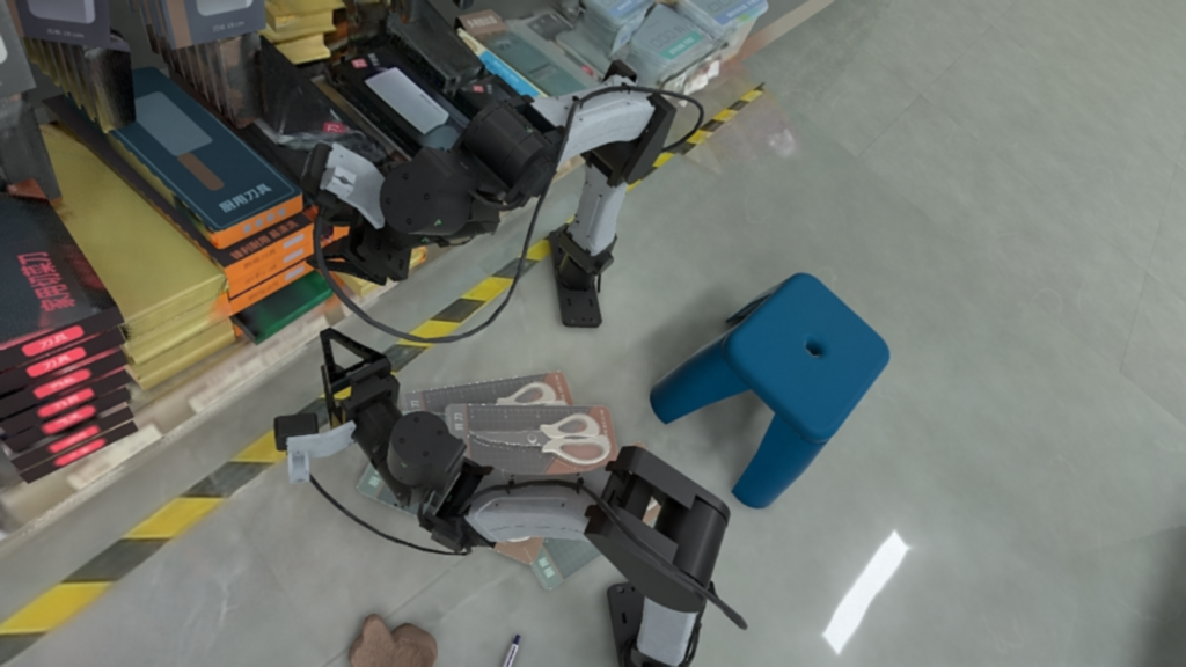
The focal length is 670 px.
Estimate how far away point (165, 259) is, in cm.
70.6
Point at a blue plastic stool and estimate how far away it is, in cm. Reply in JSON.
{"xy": [813, 331], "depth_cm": 104.3}
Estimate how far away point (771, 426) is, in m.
0.979
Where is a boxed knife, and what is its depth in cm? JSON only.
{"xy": [254, 321], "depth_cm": 78.5}
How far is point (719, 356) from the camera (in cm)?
99.1
